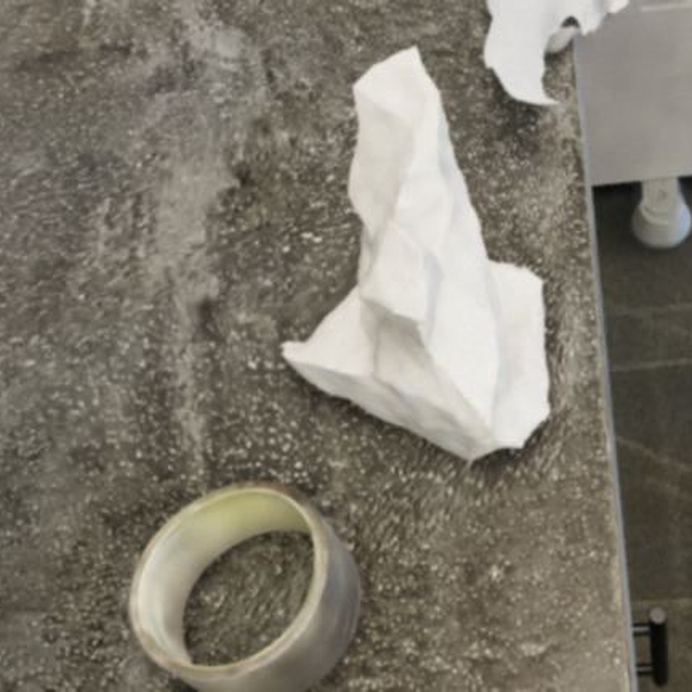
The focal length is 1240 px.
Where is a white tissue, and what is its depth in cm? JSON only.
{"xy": [417, 345], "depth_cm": 52.5}
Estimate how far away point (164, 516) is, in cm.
58.0
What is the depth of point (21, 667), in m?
0.55
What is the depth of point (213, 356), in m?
0.62
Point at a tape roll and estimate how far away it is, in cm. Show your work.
Pixel: (300, 670)
Opposite edges: (131, 586), (360, 586)
Apparent size = 360 − 131 = 229 px
Actual size ≈ 9.5 cm
Depth = focal length × actual size / apparent size = 1240 × 9.5 / 229 = 51.4 cm
